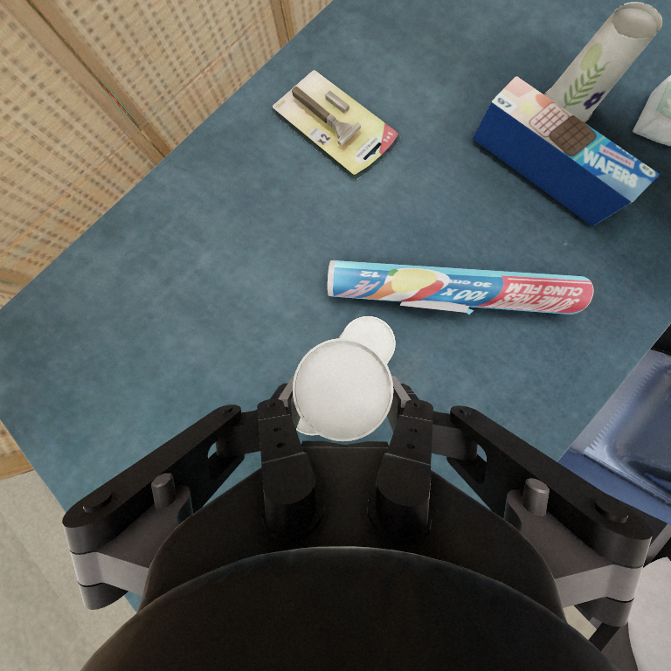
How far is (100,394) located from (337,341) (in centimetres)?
38.7

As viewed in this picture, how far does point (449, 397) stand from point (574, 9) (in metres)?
0.639

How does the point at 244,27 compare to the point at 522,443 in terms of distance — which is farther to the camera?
the point at 244,27

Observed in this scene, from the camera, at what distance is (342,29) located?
1.277 feet

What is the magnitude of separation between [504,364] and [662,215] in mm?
297

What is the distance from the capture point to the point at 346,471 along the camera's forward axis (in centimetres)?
7.0

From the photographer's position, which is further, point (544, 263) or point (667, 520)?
point (667, 520)

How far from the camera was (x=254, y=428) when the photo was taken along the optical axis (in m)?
0.103

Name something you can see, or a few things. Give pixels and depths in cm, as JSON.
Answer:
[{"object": "white paper cup", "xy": [601, 69], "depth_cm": 28.1}, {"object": "yellow razor package", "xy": [341, 122], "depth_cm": 33.9}]

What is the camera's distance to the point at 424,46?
0.374 m

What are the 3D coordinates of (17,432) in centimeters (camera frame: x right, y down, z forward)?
(-43.8, 13.4, 32.2)

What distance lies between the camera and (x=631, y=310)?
0.970 ft

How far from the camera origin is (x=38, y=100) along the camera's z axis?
0.440 meters

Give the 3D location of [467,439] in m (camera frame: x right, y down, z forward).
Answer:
(0.055, 0.043, 0.097)

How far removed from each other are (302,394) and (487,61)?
1.884 ft

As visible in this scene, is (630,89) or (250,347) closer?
(250,347)

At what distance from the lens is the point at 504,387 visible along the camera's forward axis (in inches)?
11.48

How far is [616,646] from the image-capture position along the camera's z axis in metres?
0.239
